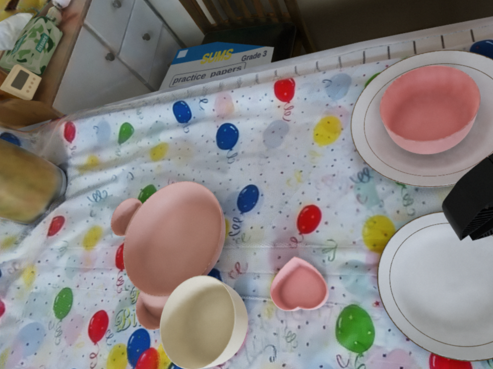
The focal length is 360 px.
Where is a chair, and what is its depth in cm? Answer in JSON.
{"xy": [273, 28], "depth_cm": 114.5}
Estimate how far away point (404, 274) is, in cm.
40.9
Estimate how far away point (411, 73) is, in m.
0.456
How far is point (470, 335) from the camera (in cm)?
36.0
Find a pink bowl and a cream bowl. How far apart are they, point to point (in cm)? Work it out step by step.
Pink bowl: pixel (409, 117), depth ≈ 48.4 cm
Cream bowl: pixel (204, 324), depth ≈ 48.5 cm
Offset in the image plane ≈ 39.1 cm
Depth offset = 48.5 − 48.4 = 0.1 cm
Distance = √(offset in the image plane² + depth offset²) = √(39.1² + 0.1²) = 39.1 cm
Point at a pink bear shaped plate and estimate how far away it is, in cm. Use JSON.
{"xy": [163, 229], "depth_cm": 58.3}
